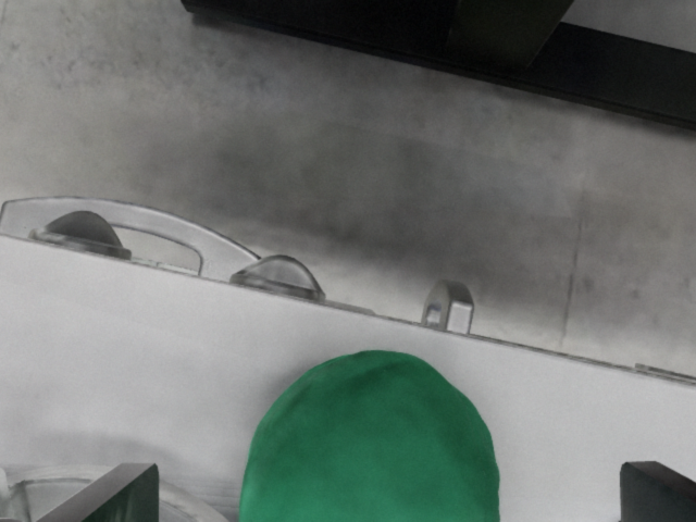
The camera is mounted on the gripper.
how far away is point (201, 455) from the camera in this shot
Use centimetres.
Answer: roughly 18.9 cm
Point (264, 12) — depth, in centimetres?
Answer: roughly 62.1 cm
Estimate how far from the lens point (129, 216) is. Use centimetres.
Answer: roughly 30.8 cm
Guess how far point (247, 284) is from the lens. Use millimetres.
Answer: roughly 225 mm
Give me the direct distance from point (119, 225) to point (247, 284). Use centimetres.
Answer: roughly 11.5 cm
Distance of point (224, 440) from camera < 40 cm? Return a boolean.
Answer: true
